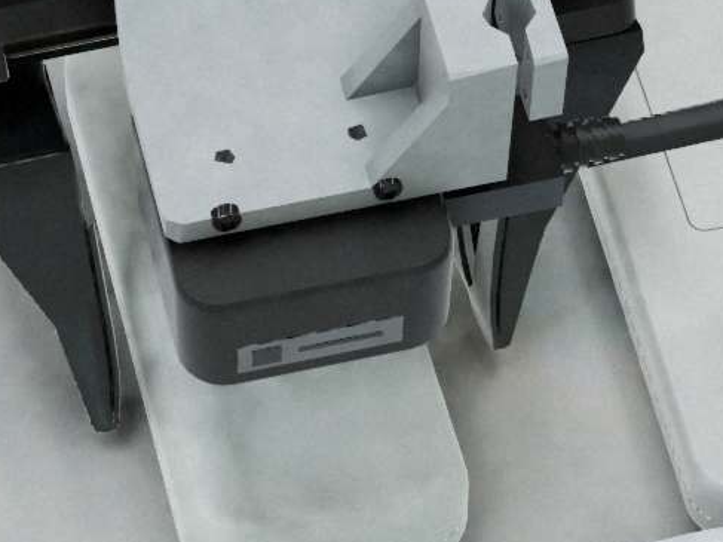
Seen from the camera, the spot at (339, 518) lies further off than the spot at (267, 287) by about 0.09 metres.
The spot at (336, 98) is at a depth of 0.56 metres.
The spot at (358, 189) has a depth from the camera of 0.55 metres.
A string stretched from the spot at (358, 189) to the spot at (339, 518) would measure 0.10 metres.
In camera coordinates, the spot at (406, 495) has a depth of 0.64 metres.
The range from the camera to the spot at (607, 126) is 0.57 metres.
